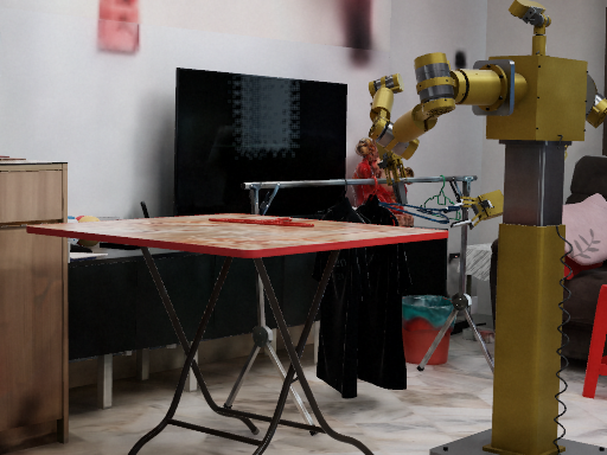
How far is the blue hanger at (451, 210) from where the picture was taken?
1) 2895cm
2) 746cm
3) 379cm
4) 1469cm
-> 3
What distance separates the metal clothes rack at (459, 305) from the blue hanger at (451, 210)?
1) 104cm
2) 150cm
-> 1
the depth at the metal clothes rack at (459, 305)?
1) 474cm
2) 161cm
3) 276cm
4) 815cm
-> 1
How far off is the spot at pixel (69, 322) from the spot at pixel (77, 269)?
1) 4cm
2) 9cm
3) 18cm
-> 3
